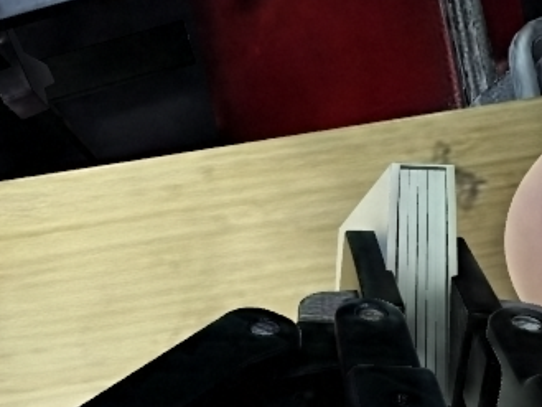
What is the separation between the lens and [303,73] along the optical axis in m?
1.195

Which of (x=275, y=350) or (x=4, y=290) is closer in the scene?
(x=275, y=350)

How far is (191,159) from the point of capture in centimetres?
39.8

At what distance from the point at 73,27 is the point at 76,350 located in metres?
0.921

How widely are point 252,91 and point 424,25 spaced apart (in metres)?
0.294

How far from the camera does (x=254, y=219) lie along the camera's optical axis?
0.393 m

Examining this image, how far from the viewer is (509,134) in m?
0.405

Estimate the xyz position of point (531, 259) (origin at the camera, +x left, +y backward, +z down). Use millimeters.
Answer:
(-113, -328, 24)

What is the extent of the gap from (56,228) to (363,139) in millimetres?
169

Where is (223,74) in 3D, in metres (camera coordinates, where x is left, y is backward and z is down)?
(0.076, -1.191, -0.203)

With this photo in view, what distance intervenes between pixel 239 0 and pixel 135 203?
88.2 centimetres

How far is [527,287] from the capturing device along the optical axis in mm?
343

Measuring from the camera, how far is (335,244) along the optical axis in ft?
1.287

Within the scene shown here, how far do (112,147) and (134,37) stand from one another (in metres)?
0.173

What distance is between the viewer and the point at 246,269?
0.389m

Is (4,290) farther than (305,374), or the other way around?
(4,290)

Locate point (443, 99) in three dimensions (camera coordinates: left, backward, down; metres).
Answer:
(-0.271, -1.194, -0.163)

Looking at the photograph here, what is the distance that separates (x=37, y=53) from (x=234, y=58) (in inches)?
12.41

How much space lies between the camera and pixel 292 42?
120.4 centimetres

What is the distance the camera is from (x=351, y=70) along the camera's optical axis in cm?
119.8
